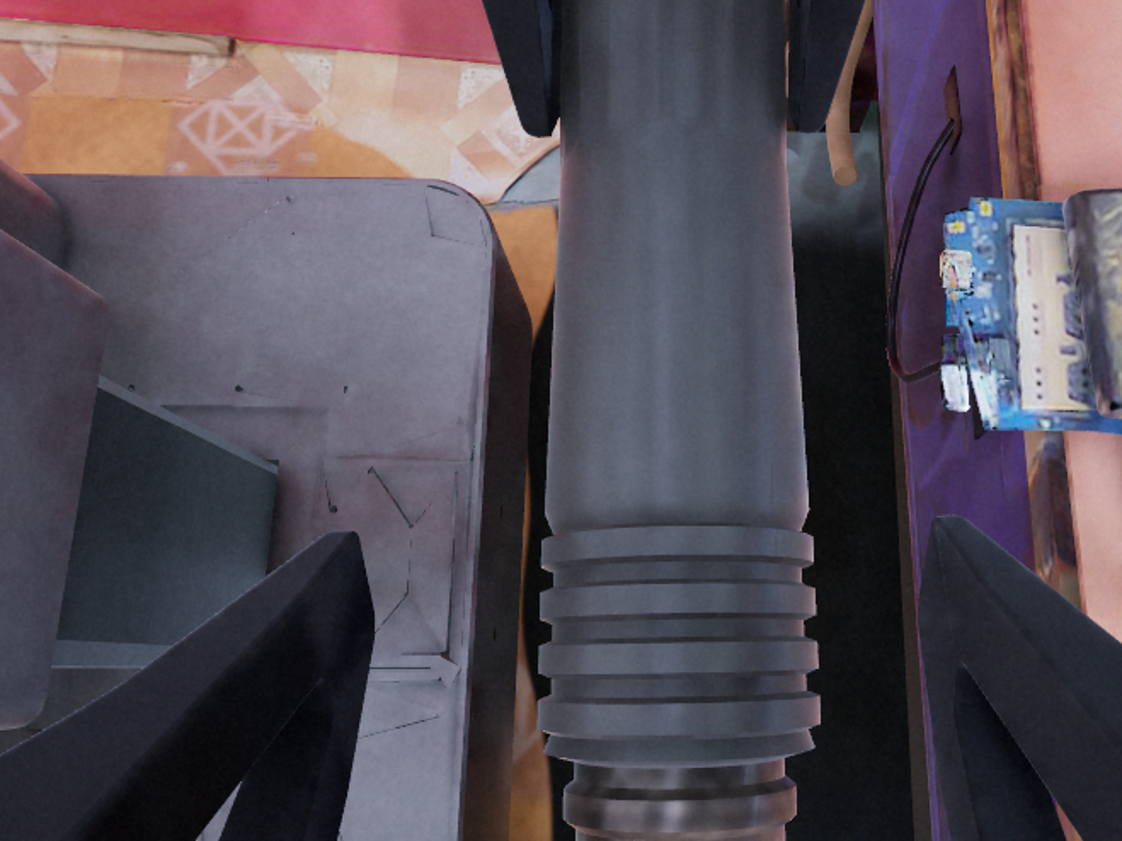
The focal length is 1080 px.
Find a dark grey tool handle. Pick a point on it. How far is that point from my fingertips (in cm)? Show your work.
Where the fingertips would meet: at (644, 571), depth ≈ 11.2 cm
Dark grey tool handle: at (704, 21), depth ≈ 13.3 cm
Forward = object depth - fingertip depth = 13.3 - 11.2 = 2.1 cm
Right of the fingertips ≈ 0.6 cm
Down from the fingertips ≈ -6.3 cm
Distance = sqrt(forward^2 + right^2 + down^2) = sqrt(2.1^2 + 0.6^2 + (-6.3)^2) = 6.7 cm
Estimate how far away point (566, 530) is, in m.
0.123
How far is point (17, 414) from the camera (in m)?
0.370
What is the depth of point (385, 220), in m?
0.703
